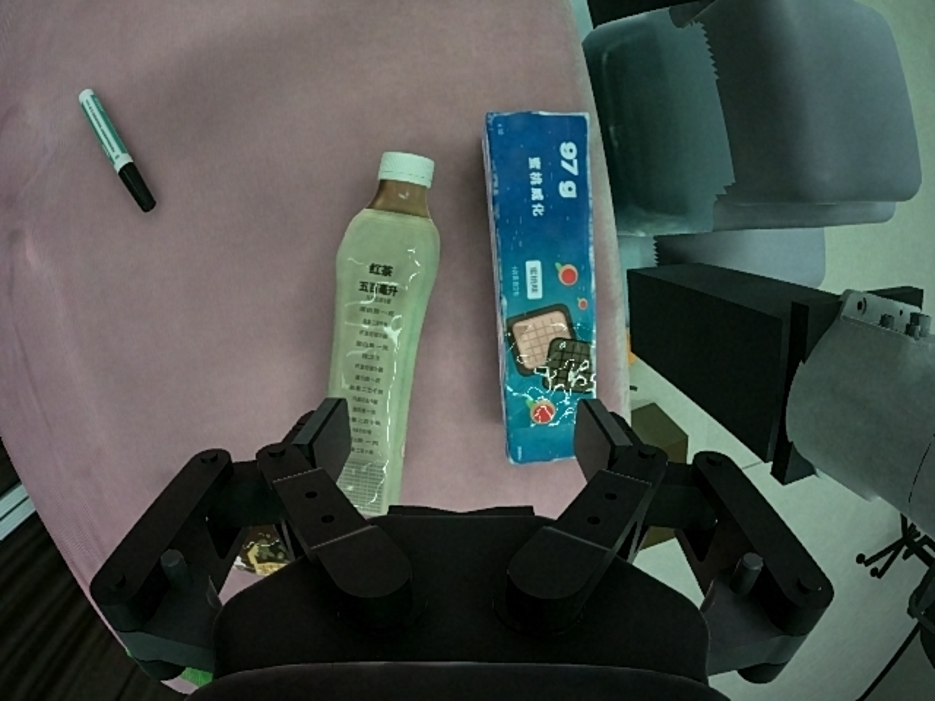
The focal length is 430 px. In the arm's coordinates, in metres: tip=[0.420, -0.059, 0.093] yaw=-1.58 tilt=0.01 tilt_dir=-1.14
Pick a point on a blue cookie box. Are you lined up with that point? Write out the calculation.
Blue cookie box: at (531, 364)
Going straight down, the gripper lands at: (461, 329)
Offset right in the picture: about 0.040 m
Offset up in the picture: about -0.010 m
Picture right, in the arm's axes = (cos(yaw), sin(yaw)) = (cos(-1.58), sin(-1.58)) = (-0.009, -1.000)
Picture up, in the arm's axes = (-sin(yaw), cos(yaw)) = (1.000, -0.009)
Move = offset right * picture right + offset up * picture up = 0.040 * (-0.009, -1.000) + (-0.010) * (1.000, -0.009) = (-0.010, -0.040) m
Goal = tip + move = (0.420, -0.059) + (-0.010, -0.040) = (0.410, -0.099) m
Length of the move = sqrt((-0.010)^2 + (-0.040)^2) = 0.041 m
Lined up (within 0.02 m)? 0.041 >= 0.02, so no
